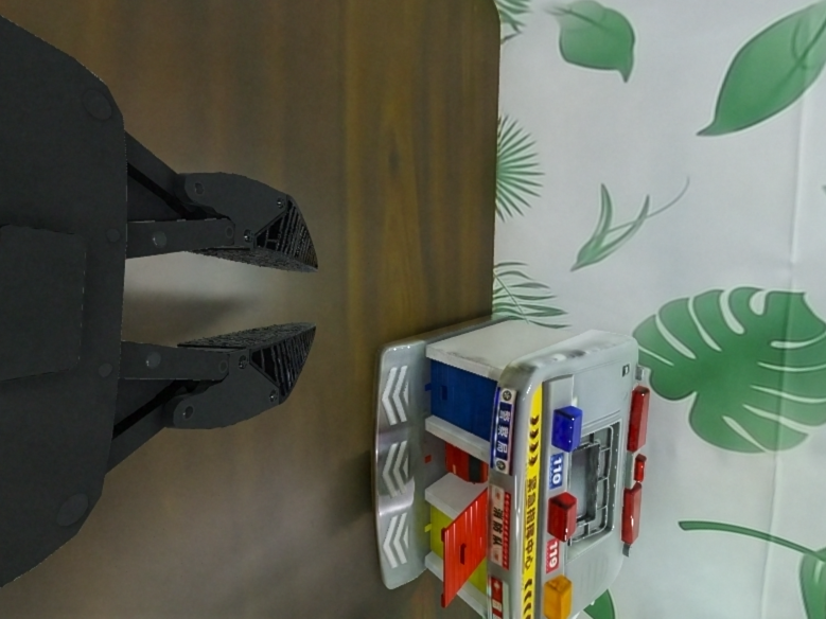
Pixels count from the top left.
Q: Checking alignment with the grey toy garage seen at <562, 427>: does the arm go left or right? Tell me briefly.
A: For the grey toy garage seen at <562, 427>, it's right.
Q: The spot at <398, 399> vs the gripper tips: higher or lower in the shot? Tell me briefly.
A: The spot at <398, 399> is lower in the shot.
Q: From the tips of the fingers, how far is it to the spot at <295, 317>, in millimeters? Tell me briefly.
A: 76 mm away.
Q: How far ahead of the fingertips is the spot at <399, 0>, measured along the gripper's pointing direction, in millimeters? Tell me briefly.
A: Roughly 99 mm ahead of the tips.
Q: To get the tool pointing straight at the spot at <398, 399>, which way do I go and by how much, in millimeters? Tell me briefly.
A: Just 18 mm right and 89 mm down.
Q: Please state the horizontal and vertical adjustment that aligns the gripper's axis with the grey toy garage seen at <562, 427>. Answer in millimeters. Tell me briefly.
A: Move the gripper 148 mm right and 93 mm down.
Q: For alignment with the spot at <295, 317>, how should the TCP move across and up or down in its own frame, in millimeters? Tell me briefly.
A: Go 41 mm left and 14 mm down.
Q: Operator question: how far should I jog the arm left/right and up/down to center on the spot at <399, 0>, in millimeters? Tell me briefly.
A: 24 mm right and 243 mm up, then it's aligned.
